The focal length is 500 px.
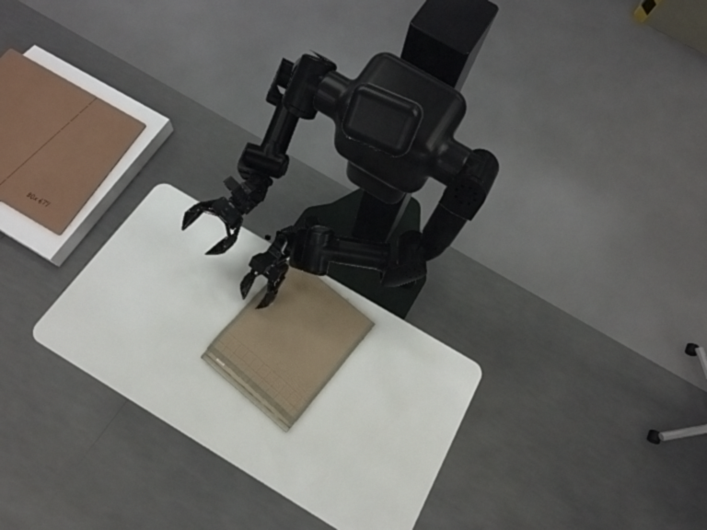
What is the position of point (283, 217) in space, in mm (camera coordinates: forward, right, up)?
(2470, -351, 236)

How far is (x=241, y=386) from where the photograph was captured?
1.410 metres

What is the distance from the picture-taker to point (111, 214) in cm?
237.1

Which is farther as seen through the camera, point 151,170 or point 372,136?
point 151,170

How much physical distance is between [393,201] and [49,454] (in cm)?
175.0

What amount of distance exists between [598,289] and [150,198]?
85.02 inches

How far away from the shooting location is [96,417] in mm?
2066

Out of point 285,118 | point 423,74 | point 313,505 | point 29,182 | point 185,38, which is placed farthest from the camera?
point 185,38

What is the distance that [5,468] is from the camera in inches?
77.40

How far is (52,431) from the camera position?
6.661 feet

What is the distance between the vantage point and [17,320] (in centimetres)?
215.9

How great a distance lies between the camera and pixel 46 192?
89.01 inches

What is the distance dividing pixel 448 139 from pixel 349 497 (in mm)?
970

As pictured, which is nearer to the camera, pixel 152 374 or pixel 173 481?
pixel 152 374

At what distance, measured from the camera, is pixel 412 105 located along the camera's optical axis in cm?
97.7

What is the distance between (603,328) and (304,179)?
1.681 m

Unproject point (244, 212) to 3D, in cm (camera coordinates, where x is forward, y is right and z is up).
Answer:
(140.9, -31.0, 15.1)
